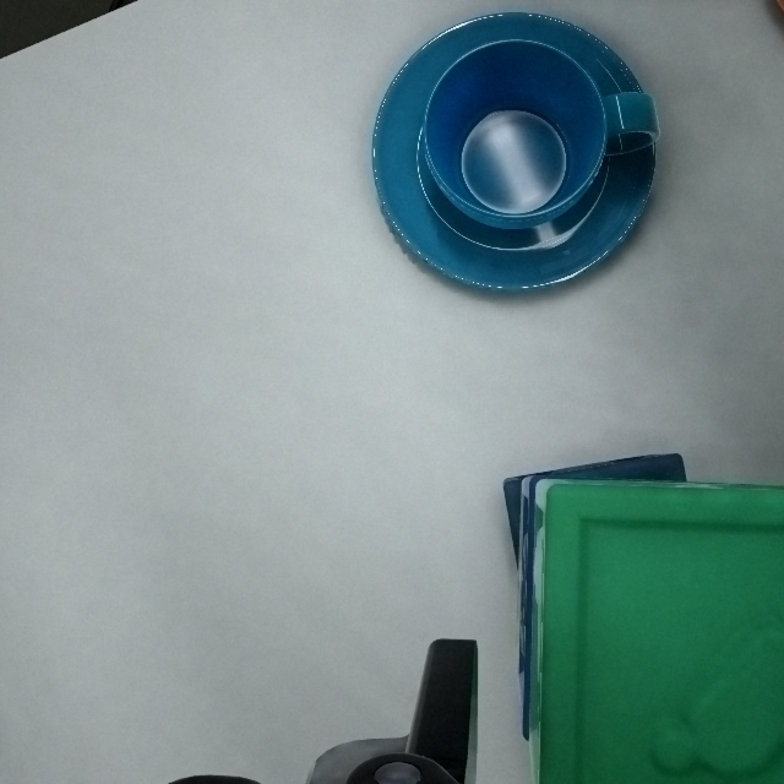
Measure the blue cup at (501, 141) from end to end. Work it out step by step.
Actual size ≈ 5.9 cm
Edges: (441, 189), (589, 73)
Size in pixels = √((589 − 441)² + (189 − 73)²) = 188 px
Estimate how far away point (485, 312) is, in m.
0.371
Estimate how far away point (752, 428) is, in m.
0.364
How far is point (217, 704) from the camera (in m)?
0.365
